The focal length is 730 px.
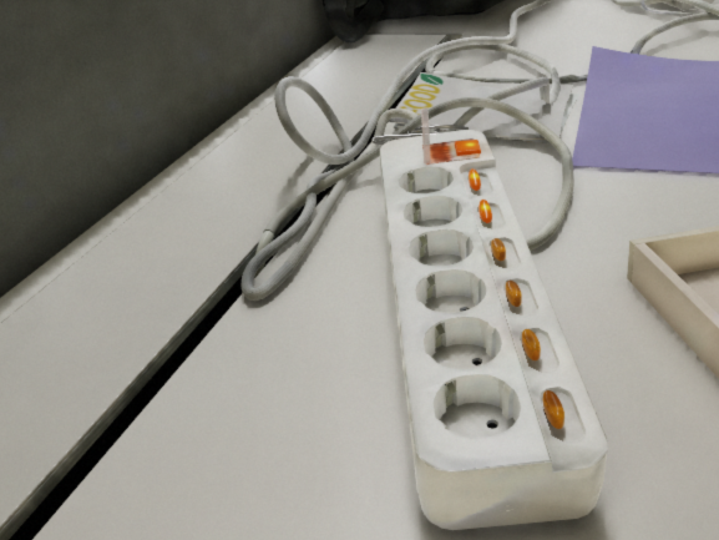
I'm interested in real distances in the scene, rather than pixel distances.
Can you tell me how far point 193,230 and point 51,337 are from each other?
0.485 ft

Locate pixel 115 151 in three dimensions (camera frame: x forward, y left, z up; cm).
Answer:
(60.1, 20.9, 10.1)

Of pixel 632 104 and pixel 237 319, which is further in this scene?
pixel 632 104

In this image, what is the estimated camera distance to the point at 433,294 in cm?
41.9

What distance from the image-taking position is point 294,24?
0.877 m

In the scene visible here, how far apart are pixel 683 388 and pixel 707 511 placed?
0.077 meters

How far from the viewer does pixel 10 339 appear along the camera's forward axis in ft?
1.508

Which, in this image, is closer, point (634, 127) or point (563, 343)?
point (563, 343)

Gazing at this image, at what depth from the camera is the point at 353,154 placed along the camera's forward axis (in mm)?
641

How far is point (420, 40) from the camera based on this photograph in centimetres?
93.5

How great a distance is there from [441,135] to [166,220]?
0.753 feet

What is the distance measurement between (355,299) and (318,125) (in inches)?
12.00

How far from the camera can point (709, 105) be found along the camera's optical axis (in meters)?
0.679

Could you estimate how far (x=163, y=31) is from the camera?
2.101ft

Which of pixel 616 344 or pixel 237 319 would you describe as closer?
pixel 616 344

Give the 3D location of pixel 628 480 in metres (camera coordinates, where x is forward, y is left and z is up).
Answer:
(0.341, -0.120, -0.095)

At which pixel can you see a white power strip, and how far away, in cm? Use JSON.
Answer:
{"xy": [480, 419], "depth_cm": 33.9}

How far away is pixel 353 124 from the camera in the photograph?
2.363 feet
